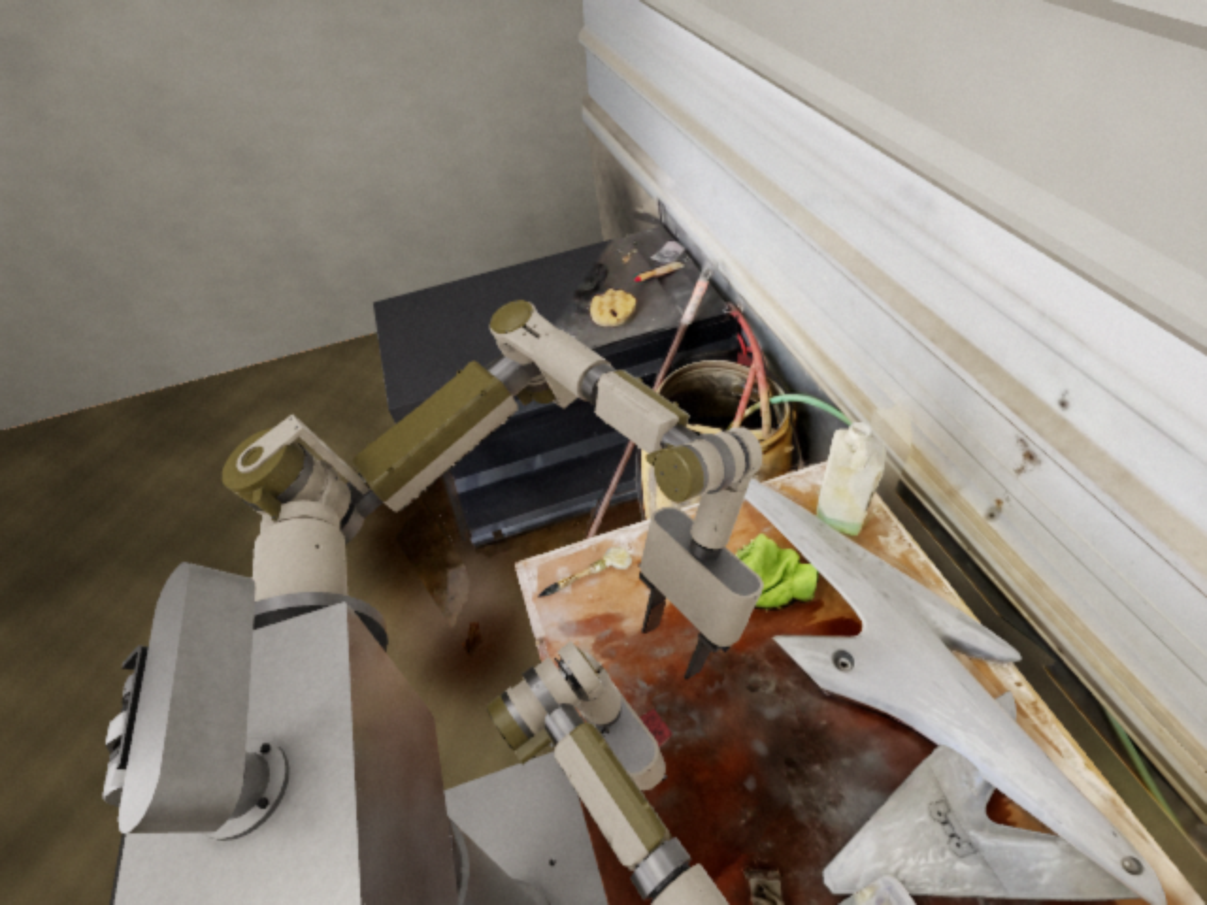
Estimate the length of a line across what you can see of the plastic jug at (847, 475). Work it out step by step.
True size: about 8.6 cm
Edge pixels: (826, 471), (878, 483)
Size in pixels = sqrt((878 - 826)^2 + (483 - 471)^2) = 53 px
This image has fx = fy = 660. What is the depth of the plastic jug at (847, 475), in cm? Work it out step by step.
Depth = focal length * true size / size in pixels = 660 * 8.6 / 53 = 107.1 cm
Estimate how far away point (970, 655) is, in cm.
101.0
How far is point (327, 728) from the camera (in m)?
0.508
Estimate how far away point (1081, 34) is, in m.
0.772
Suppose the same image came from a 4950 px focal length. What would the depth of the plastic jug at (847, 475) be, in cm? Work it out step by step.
Depth = focal length * true size / size in pixels = 4950 * 8.6 / 53 = 803.2 cm
